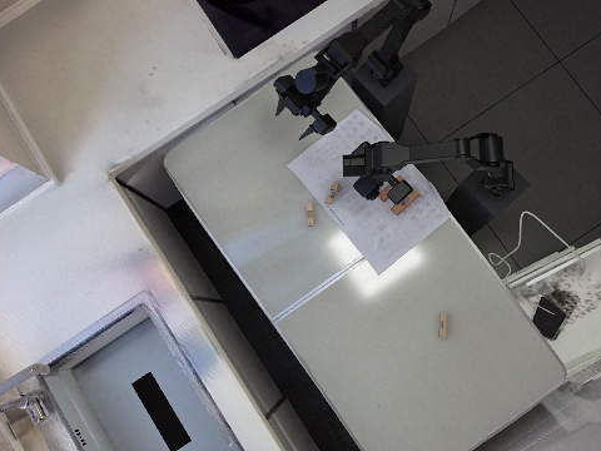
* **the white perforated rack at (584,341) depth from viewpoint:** 219 cm
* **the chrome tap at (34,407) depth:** 185 cm
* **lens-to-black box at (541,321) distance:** 220 cm
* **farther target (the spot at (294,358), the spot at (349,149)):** the spot at (294,358)
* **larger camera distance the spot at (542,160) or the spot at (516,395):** the spot at (542,160)
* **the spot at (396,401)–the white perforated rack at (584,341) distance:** 65 cm
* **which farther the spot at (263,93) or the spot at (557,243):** the spot at (557,243)
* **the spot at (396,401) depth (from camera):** 198 cm
